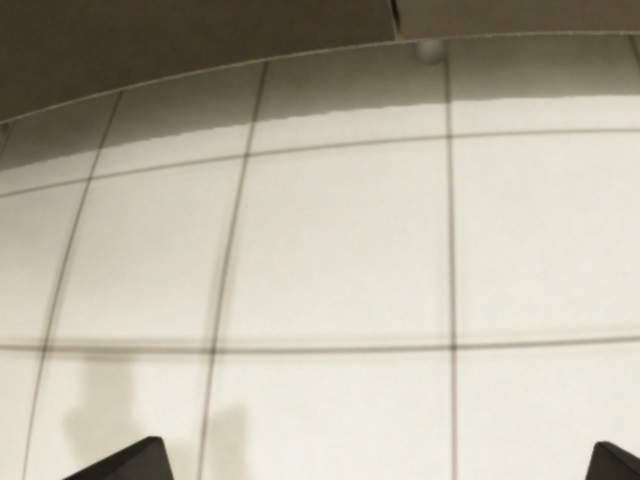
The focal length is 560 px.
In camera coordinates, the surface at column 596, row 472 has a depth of 9.6cm.
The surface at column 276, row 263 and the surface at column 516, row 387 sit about 23.0cm from each other.
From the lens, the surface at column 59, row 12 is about 40.3cm away.
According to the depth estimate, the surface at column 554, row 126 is 48.2cm from the camera.
